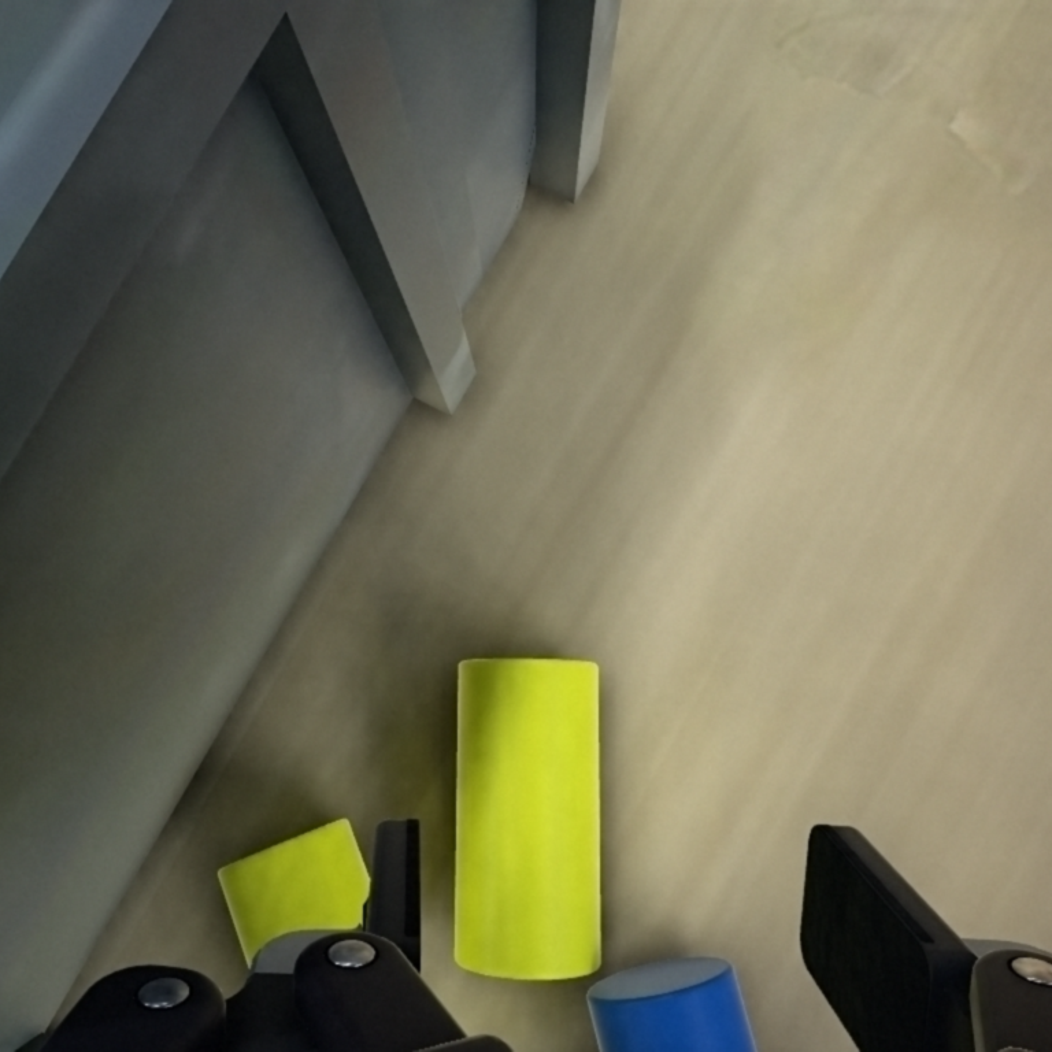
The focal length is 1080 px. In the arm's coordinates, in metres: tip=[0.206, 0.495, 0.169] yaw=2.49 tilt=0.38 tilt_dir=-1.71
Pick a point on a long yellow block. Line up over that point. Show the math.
Long yellow block: at (500, 777)
Where the gripper would land: (610, 824)
Gap right in the picture ≈ -0.022 m
Gap up in the picture ≈ 0.011 m
Picture right, in the arm's axes = (cos(yaw), sin(yaw)) = (cos(2.49), sin(2.49)) = (-0.795, 0.606)
Picture up, in the arm's axes = (-sin(yaw), cos(yaw)) = (-0.606, -0.795)
Move = gap right · picture right + gap up · picture up = -0.022 · (-0.795, 0.606) + 0.011 · (-0.606, -0.795) = (0.011, -0.022) m
New position = tip + move = (0.206, 0.495) + (0.011, -0.022) = (0.217, 0.473) m
Length of the move = √(0.011² + (-0.022)²) = 0.025 m
Lined up to begin with (within 0.02 m)? 0.025 ≥ 0.02, so no
